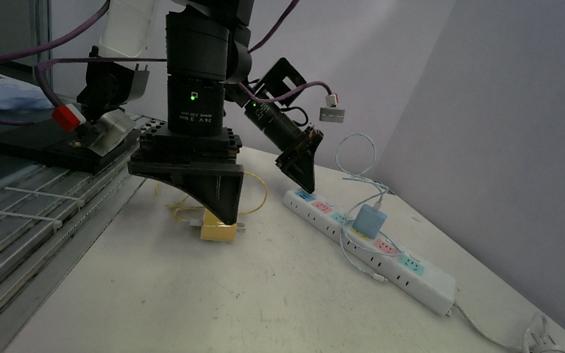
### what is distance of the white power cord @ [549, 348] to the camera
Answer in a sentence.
Its depth is about 29.0 cm.

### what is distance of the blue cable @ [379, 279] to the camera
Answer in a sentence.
Its depth is about 34.5 cm.

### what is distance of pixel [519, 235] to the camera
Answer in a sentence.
Its depth is about 48.8 cm.

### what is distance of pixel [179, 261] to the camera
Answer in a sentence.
Its depth is about 26.7 cm.

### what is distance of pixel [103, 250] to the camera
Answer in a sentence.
Its depth is about 24.9 cm.

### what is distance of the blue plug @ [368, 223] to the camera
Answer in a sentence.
Its depth is about 38.9 cm.

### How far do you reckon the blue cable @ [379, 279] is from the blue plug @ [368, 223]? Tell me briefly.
Approximately 8.5 cm.

